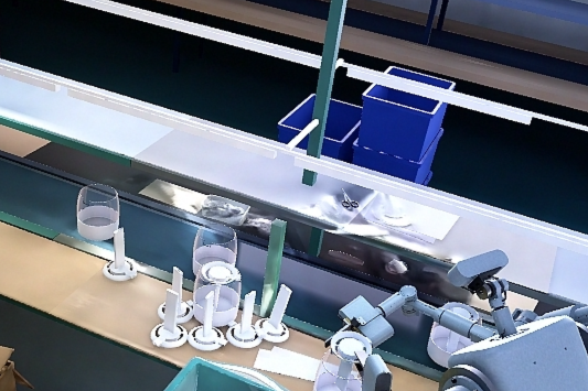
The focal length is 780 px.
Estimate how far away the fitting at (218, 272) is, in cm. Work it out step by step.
Physical span ≈ 11.3 cm
Edge pixels: (203, 276), (235, 269)
Span in pixels = √((235 − 203)² + (276 − 269)²) = 33 px
Depth = focal length × physical span / span in pixels = 780 × 11.3 / 33 = 267.1 cm
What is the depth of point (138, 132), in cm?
280.2
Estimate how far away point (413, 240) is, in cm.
240.3
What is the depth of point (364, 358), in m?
2.148
